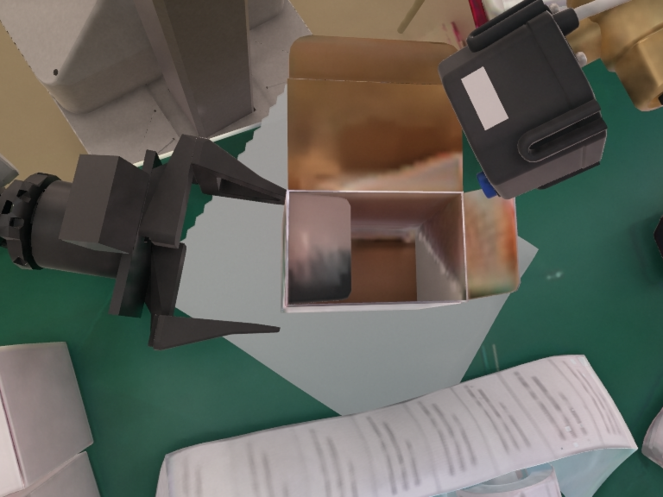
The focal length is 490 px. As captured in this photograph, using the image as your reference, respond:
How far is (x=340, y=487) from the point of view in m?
0.32

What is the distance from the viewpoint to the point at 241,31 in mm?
698

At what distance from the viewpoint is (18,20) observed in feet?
2.68

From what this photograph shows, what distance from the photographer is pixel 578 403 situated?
35.4 centimetres

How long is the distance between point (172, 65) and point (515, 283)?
2.050 ft

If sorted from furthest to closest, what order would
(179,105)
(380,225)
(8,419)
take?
(179,105) > (380,225) > (8,419)

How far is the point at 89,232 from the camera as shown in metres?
0.23

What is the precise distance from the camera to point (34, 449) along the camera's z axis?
27.7 cm

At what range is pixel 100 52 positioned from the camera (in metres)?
0.81

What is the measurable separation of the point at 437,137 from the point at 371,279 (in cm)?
13.2

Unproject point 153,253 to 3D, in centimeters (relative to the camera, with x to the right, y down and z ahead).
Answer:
(-12.2, 0.3, 33.9)

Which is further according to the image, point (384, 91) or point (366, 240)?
point (366, 240)

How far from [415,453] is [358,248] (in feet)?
0.52

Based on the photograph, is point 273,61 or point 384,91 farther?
point 273,61

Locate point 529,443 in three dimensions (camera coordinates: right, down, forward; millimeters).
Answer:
(136, 134, 336)

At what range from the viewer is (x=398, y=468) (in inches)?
12.63

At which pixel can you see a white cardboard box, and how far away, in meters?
(411,223), 0.383 meters

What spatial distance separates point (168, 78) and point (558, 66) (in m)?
0.80
